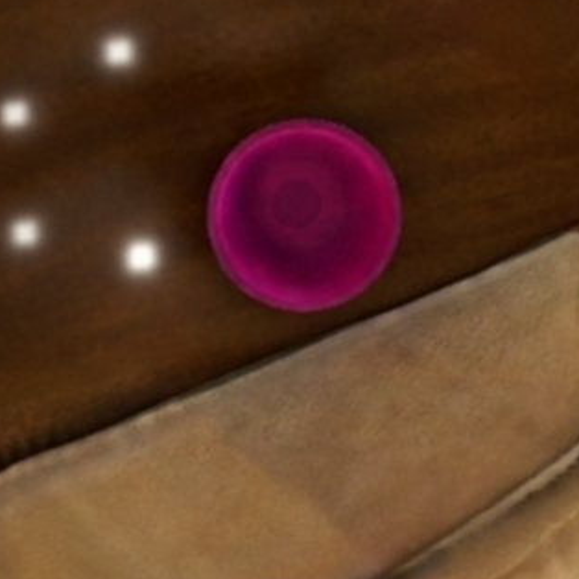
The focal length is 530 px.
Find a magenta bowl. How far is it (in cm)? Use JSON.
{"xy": [308, 248], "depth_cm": 19.0}
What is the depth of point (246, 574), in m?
0.241
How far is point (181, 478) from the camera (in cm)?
21.6
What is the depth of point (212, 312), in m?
0.202
